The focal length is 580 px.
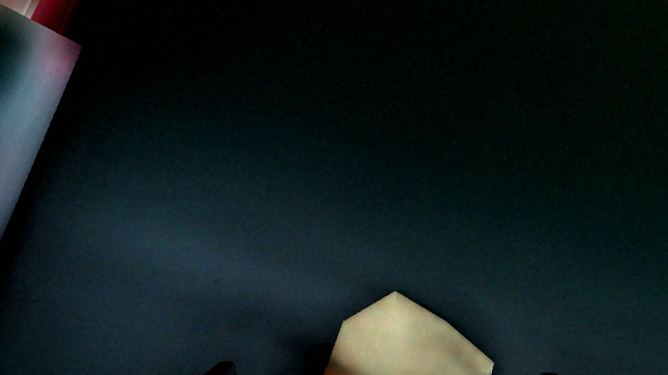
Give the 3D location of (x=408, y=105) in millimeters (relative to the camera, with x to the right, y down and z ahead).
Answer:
(17, -18, 132)

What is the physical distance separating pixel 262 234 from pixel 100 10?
0.220 ft

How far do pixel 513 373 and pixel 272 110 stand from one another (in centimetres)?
7.8

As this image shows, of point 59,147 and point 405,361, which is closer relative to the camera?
point 405,361

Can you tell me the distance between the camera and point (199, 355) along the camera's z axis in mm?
129

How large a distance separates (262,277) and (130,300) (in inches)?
1.21

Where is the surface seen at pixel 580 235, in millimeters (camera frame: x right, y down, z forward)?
(53, 10, 125)

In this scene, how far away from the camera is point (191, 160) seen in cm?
13.5

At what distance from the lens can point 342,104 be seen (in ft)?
0.437

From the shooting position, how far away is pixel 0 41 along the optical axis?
0.336ft

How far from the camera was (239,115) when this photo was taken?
0.135m

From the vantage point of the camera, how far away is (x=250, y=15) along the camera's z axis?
0.138 m

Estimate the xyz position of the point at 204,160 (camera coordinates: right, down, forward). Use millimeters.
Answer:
(-30, -6, 135)

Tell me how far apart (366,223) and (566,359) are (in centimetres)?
5.1

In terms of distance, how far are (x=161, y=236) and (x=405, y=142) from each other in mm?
59

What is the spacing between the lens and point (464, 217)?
0.128 meters

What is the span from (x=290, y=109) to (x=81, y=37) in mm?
54

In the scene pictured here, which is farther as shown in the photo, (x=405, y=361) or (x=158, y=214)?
(x=158, y=214)

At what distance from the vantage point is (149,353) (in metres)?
0.130

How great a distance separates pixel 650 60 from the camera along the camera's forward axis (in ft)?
0.421
